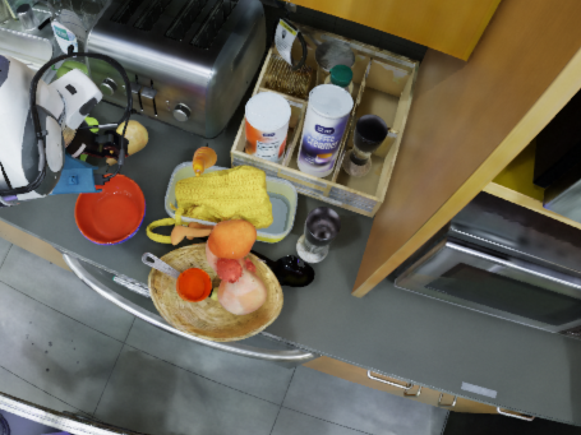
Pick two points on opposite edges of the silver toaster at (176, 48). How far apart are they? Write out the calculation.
Real span ≈ 34.5 cm
Endpoints: (94, 18), (253, 77)
Span in pixels = √((253 − 94)² + (77 − 18)²) = 170 px
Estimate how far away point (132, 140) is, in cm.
93.6
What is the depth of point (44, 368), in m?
1.58
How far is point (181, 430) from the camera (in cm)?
150.6
